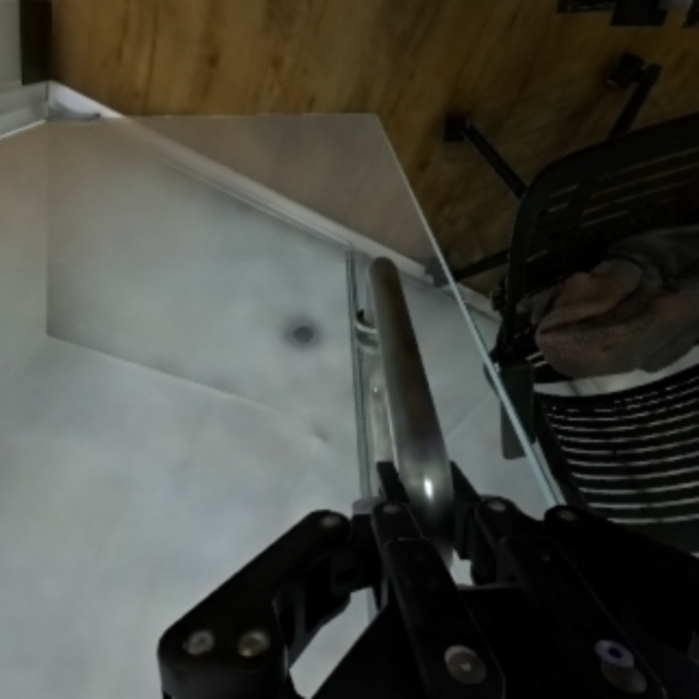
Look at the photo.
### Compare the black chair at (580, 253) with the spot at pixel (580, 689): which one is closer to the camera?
the spot at pixel (580, 689)

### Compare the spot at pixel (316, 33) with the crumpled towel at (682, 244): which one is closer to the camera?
the crumpled towel at (682, 244)

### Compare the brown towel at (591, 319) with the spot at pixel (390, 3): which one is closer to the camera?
the brown towel at (591, 319)

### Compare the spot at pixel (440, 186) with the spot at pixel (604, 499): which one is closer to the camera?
the spot at pixel (604, 499)

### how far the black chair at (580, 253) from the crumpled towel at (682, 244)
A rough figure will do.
16 centimeters

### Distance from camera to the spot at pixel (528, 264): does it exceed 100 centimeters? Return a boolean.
false

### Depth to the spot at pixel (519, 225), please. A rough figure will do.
74 centimeters

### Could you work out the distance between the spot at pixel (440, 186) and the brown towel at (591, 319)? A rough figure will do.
61 centimeters

